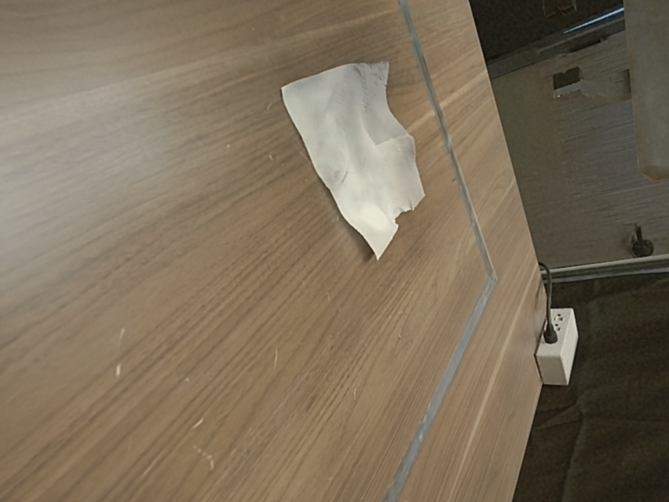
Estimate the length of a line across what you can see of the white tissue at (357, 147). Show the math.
Real span ≈ 14.5 cm
Endpoints: (331, 69), (390, 241)
Apparent span = sqrt((390 - 331)^2 + (241 - 69)^2) = 182 px
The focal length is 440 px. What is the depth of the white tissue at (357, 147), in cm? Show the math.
Distance from the camera = focal length * real span / apparent span = 440 * 14.5 / 182 = 35.1 cm
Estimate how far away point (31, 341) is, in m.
0.19
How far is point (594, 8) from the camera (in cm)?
147.7
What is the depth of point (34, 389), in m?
0.19
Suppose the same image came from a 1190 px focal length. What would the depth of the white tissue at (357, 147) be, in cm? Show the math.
Distance from the camera = focal length * real span / apparent span = 1190 * 14.5 / 182 = 94.8 cm
